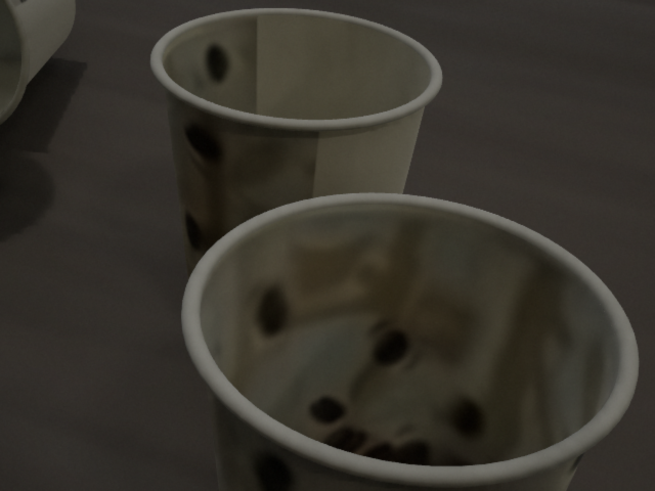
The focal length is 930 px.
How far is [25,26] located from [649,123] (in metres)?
0.29

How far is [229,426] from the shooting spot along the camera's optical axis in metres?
0.15

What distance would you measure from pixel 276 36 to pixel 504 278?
0.416 feet

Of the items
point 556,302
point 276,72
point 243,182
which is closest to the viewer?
point 556,302

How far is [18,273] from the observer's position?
0.31 meters

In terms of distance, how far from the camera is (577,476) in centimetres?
25.5

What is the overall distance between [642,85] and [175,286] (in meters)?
0.29

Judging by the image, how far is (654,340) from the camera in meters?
0.31

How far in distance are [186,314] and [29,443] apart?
11.7 cm

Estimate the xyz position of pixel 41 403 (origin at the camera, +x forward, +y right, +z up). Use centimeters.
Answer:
(26.1, -8.1, -4.5)

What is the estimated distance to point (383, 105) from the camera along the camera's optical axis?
281 millimetres

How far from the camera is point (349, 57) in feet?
0.93

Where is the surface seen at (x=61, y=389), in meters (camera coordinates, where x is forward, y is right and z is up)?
(0.267, -0.077, -0.042)

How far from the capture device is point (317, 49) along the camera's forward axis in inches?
11.24

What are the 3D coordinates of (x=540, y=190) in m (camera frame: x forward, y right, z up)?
(0.385, 0.088, 0.023)

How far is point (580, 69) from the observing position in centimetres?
49.9

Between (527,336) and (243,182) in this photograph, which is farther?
(243,182)

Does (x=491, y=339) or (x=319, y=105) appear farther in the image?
(x=319, y=105)

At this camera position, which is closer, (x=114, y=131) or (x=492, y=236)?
(x=492, y=236)

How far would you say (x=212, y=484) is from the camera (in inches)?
9.53

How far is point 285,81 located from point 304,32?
1.7 cm

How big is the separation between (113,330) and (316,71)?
0.10m

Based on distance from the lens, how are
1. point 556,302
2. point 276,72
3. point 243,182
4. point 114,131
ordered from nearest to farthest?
point 556,302 < point 243,182 < point 276,72 < point 114,131
